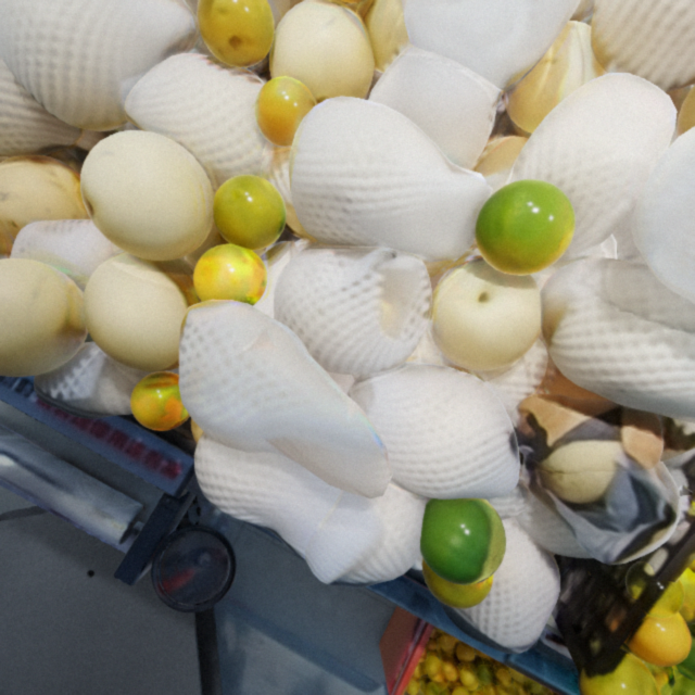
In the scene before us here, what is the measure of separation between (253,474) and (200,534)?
0.26 meters

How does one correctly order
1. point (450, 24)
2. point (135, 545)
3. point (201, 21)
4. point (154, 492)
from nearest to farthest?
1. point (450, 24)
2. point (201, 21)
3. point (135, 545)
4. point (154, 492)

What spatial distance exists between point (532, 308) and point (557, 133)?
0.10m

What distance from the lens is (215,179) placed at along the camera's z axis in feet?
1.05

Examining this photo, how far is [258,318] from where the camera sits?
0.803ft

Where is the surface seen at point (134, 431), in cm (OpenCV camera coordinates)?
(-19.6, 7.7, 38.3)

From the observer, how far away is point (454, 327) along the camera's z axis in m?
0.28

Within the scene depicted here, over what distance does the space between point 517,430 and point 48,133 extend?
423mm

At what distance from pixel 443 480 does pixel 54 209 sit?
14.26 inches

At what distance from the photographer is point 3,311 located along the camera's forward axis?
255 millimetres

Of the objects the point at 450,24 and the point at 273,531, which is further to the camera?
the point at 273,531

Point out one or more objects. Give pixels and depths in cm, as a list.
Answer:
- white net-wrapped fruit (411, 207): 24.2 cm
- bare pear (142, 168): 24.7 cm
- white foam net (264, 368): 22.8 cm

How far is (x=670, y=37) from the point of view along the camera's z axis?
23.0 cm

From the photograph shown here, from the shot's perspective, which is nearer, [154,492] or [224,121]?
[224,121]

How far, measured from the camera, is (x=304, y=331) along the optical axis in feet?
0.88

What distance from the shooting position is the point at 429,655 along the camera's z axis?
103.2 centimetres

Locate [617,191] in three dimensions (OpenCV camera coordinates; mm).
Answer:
(155, -90, 239)

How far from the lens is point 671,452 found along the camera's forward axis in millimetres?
275
